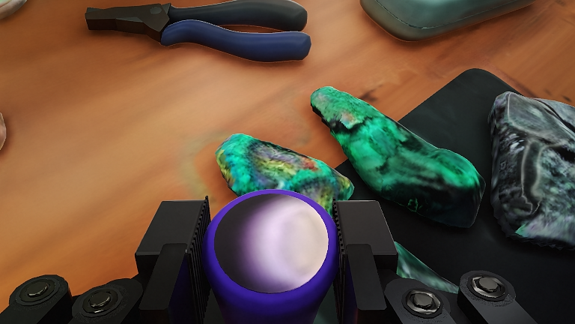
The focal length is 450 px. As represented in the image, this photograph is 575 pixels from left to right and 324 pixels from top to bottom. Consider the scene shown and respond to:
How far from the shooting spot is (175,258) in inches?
2.75

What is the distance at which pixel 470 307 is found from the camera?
62mm

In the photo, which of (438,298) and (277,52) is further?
(277,52)

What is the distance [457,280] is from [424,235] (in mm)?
25

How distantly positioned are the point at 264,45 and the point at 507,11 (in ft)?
0.64

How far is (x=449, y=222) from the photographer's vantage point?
216 millimetres

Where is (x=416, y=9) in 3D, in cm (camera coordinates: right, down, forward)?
(7.8, -9.3, 27.6)

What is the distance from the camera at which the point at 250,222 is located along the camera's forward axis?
0.08 metres

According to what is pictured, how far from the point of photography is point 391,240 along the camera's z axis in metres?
0.07

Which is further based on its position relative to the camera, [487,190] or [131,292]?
[487,190]

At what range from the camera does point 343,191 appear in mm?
211

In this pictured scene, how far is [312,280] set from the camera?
0.07 metres

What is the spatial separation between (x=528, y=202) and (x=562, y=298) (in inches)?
1.84

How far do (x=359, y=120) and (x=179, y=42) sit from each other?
115 mm

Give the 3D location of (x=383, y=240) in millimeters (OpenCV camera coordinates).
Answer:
(16, 13, 75)

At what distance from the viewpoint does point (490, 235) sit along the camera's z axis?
0.732 feet

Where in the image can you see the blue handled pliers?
(290, 46)

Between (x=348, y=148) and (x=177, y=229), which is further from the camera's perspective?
(x=348, y=148)
